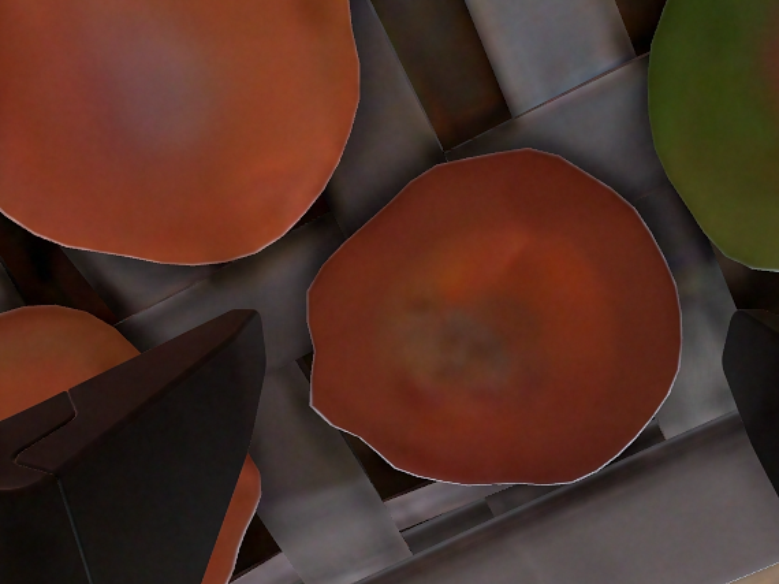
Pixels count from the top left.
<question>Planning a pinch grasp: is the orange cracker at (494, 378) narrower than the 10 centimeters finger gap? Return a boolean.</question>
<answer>true</answer>
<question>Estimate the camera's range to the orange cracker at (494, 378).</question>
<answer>~0.115 meters</answer>
